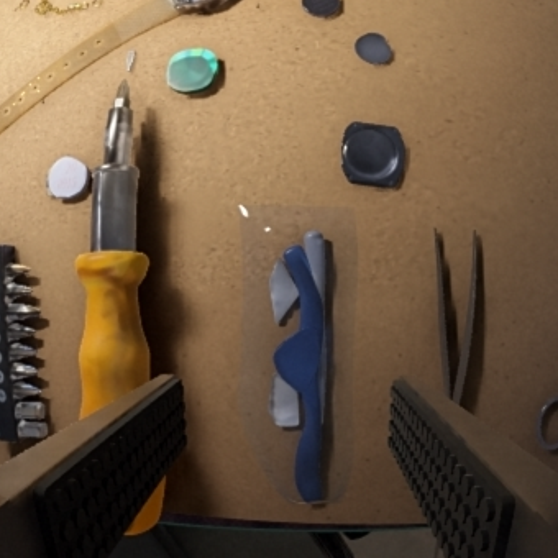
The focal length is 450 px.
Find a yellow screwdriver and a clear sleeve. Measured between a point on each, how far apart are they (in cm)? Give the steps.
Yellow screwdriver: pixel (112, 274), depth ≈ 14.0 cm
Clear sleeve: pixel (314, 271), depth ≈ 15.8 cm
Difference in the image plane ≈ 6.8 cm
Depth difference = 15.8 - 14.0 = 1.8 cm
Distance = √(difference in the image plane² + depth difference²) = √(6.8² + 1.8²) = 7.0 cm
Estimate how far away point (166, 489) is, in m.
0.179
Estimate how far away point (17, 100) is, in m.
0.153
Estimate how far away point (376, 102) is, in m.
0.157
